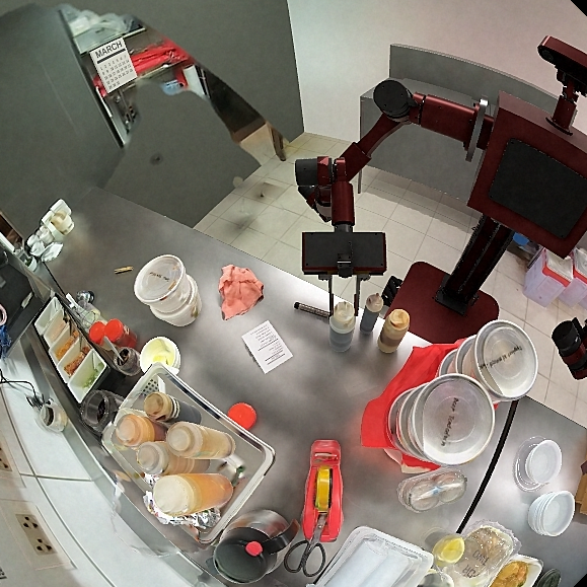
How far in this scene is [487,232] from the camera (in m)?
0.88

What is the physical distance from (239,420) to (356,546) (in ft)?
1.21

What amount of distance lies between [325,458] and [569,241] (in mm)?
731

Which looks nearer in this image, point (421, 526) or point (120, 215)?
point (421, 526)

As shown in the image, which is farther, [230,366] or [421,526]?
[230,366]

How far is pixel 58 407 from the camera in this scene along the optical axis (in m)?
0.46

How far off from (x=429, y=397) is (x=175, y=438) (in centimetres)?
39.3

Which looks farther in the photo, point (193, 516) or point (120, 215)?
point (120, 215)

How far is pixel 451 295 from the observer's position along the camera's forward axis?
120.5cm

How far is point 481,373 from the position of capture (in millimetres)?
365

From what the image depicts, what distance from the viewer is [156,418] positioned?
1.478 feet

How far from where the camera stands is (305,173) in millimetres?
537

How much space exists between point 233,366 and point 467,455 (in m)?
0.54

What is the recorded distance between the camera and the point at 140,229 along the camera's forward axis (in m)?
1.00

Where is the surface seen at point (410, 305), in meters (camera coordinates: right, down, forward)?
(0.552, 0.057, 1.265)

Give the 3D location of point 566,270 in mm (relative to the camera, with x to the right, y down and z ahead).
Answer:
(1779, -154, 1237)

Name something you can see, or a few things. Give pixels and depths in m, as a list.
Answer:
- pink cloth rag [241, 293]: 0.744 m
- white container [150, 355]: 0.668 m
- silver black thermal jug [233, 560]: 0.285 m

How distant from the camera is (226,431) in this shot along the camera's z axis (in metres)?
0.58
